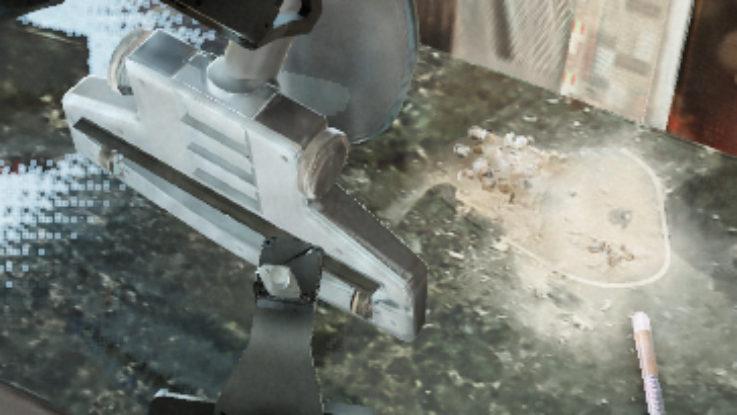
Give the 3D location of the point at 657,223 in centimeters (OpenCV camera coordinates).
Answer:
(16.6, 0.9, 118.6)

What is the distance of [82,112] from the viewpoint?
1090 millimetres

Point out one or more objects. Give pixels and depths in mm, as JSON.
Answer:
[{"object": "floor nozzle", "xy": [191, 152], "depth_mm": 1049}]

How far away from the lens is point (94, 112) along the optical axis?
3.544 feet

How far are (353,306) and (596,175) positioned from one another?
0.759 feet

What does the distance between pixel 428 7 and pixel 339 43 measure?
1.845ft

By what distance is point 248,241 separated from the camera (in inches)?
42.62

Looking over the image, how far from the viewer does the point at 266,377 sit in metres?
0.85

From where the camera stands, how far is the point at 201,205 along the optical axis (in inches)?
43.17

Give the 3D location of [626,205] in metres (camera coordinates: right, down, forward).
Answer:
(0.149, -0.001, 1.192)

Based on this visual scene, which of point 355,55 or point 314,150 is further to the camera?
point 355,55

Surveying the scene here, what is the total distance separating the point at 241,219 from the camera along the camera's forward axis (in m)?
1.04

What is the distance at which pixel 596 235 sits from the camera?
1169 millimetres

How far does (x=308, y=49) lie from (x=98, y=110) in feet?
0.49

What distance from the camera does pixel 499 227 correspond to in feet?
3.85

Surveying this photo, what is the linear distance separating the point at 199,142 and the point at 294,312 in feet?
0.69
